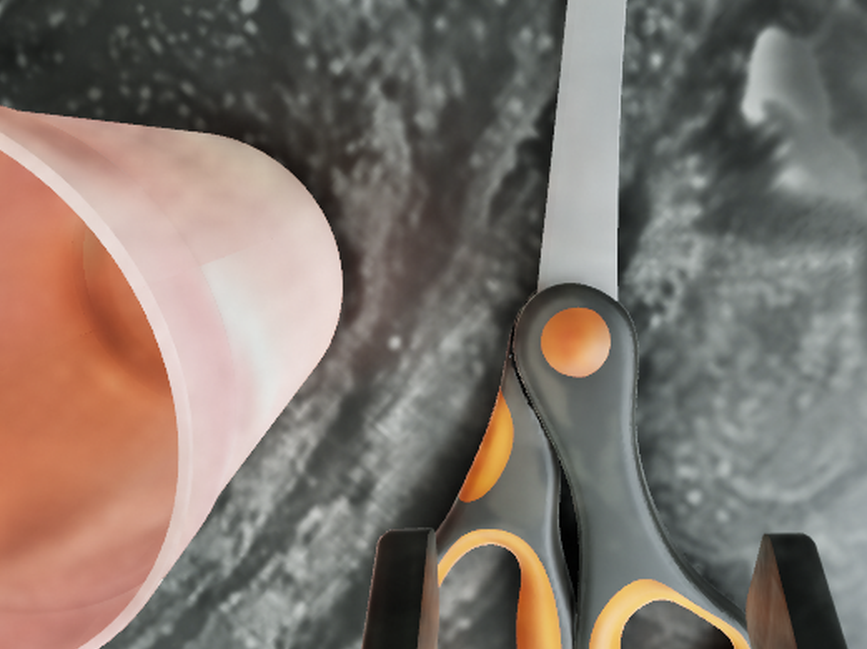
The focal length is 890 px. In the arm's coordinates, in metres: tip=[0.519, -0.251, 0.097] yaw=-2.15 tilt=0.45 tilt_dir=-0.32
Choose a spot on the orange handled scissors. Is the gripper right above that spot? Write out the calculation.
Orange handled scissors: pixel (574, 418)
Where the gripper would land: (604, 442)
Error right in the image ≈ -0.006 m
Error up in the image ≈ 0.005 m
Image right, in the arm's axes = (cos(yaw), sin(yaw)) = (cos(-2.15), sin(-2.15)) = (-0.547, -0.837)
Image up, in the arm's axes = (-sin(yaw), cos(yaw)) = (0.837, -0.547)
Move = error right · image right + error up · image up = -0.006 · (-0.547, -0.837) + 0.005 · (0.837, -0.547) = (0.007, 0.002) m
Target = tip + move = (0.519, -0.251) + (0.007, 0.002) = (0.526, -0.249) m
Distance to move = √(0.007² + 0.002²) = 0.007 m
Lined up (within 0.02 m)? 0.007 < 0.02, so yes
